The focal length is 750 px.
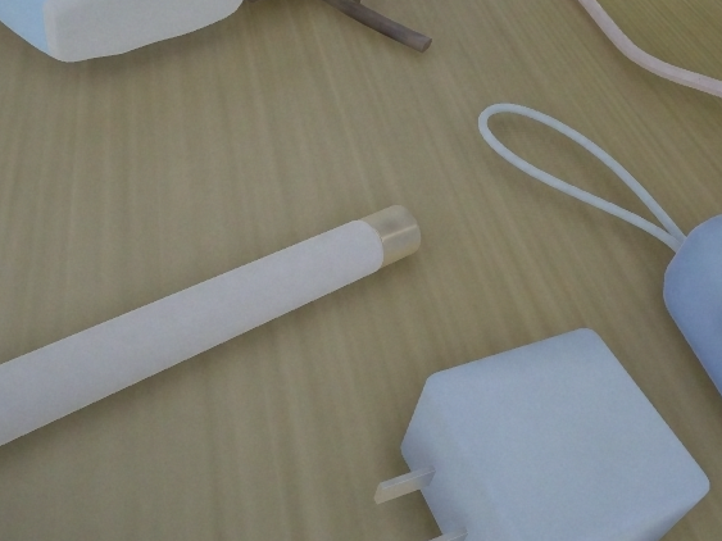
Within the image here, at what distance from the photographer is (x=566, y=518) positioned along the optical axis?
0.412 ft

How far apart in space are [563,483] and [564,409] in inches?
0.61

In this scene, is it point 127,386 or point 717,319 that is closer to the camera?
point 127,386

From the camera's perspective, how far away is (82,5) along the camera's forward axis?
20.7 cm

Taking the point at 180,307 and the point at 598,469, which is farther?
the point at 180,307

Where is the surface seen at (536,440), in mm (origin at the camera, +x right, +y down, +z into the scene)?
(32, 30, 135)

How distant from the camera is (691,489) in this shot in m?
0.133

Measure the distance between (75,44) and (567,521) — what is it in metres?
0.179

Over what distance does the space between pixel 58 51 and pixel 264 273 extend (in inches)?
3.89

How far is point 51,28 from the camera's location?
206 millimetres

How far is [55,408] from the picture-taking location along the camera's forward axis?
0.471 feet

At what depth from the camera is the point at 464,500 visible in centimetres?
13.5

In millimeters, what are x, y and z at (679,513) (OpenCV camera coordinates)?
(58, 44, 136)

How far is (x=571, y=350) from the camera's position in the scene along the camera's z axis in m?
0.151

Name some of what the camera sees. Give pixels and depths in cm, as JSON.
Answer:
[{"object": "white marker", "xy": [53, 383], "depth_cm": 14.2}, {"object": "charger plug", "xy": [494, 432], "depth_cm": 13.5}]

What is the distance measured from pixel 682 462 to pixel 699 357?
5.7 cm

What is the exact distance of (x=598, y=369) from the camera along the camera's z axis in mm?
148
